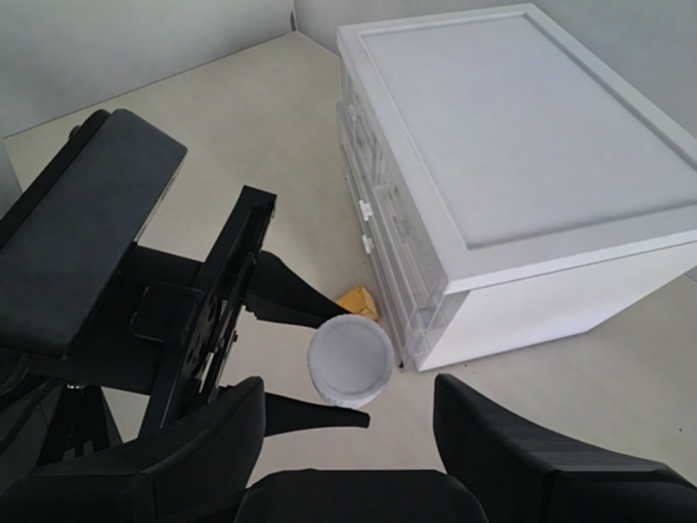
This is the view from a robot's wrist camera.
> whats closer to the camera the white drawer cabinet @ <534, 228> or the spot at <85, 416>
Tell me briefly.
The white drawer cabinet @ <534, 228> is closer.
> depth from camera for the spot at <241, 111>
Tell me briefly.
Approximately 691 mm.
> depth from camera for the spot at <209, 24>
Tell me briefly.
The spot at <209, 24> sits about 746 mm away.
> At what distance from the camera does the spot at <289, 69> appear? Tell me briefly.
Close to 775 mm.
